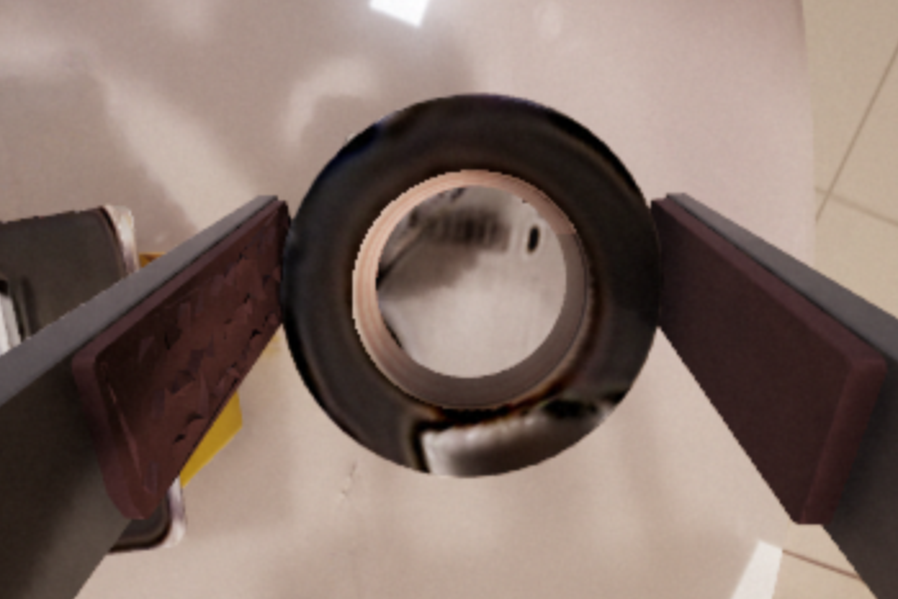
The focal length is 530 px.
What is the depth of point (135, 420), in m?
0.05
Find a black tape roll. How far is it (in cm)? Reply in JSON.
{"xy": [438, 145], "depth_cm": 8.6}
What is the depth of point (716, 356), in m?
0.07
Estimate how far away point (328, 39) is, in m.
0.15
